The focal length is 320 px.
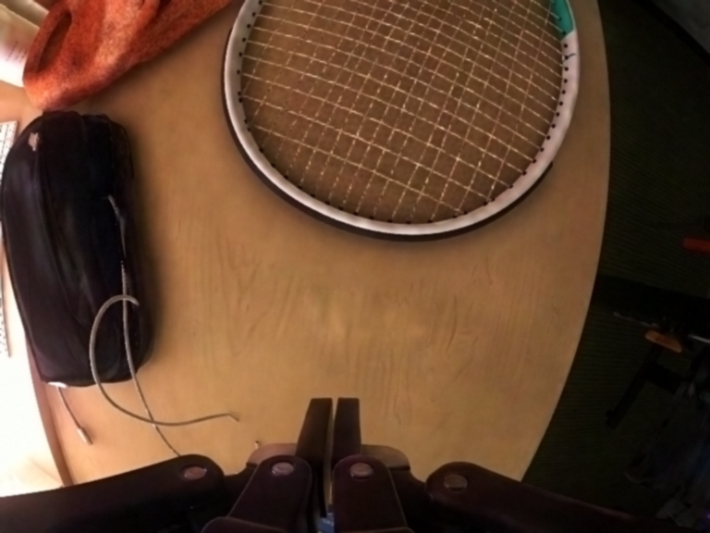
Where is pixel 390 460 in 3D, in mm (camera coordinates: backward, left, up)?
(-68, -9, -46)

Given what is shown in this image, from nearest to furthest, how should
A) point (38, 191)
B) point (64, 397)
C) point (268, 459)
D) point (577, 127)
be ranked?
point (268, 459) < point (38, 191) < point (577, 127) < point (64, 397)

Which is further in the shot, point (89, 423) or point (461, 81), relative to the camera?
point (89, 423)

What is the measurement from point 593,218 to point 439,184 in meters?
0.145

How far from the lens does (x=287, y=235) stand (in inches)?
8.92

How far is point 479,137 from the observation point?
0.716 feet

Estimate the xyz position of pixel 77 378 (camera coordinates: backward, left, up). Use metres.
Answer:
(-0.188, 0.231, -0.093)

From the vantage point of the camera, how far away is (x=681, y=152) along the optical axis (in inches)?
36.90

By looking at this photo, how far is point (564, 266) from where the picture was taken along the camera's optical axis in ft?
0.751

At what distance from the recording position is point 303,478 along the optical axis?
0.054m

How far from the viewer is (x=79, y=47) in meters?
0.156

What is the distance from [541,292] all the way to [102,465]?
510 millimetres

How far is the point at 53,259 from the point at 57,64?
0.167 meters

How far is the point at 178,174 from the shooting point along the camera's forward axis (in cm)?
22.1

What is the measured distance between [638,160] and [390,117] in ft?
4.680

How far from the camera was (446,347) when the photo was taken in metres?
0.236

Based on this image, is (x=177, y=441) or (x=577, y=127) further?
(x=177, y=441)

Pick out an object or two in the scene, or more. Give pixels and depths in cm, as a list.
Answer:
- tennis racket (531,173): 20.1 cm
